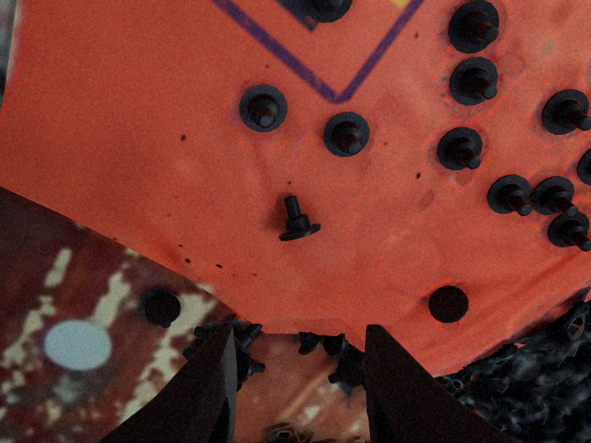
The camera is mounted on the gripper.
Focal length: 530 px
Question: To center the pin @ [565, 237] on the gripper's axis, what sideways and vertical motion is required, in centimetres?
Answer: right 9.2 cm / down 1.3 cm

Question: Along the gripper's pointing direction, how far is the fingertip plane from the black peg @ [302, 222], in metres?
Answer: 0.060 m

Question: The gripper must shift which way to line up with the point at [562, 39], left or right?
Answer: right

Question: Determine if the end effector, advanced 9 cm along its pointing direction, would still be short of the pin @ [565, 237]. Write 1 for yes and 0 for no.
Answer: 0

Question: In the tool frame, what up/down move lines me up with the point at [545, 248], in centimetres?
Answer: down 2.2 cm

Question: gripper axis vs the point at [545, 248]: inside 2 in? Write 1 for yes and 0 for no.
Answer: 0

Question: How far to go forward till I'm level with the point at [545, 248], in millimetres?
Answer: 76 mm

